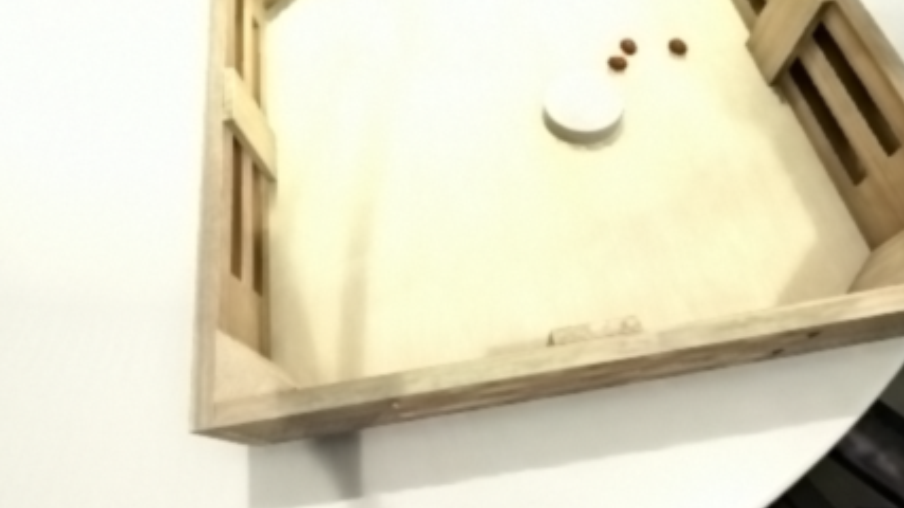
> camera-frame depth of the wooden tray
The camera is 23.1 centimeters from the wooden tray.
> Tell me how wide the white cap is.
About 3.9 centimeters.
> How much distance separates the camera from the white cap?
The depth is 25.2 centimeters.
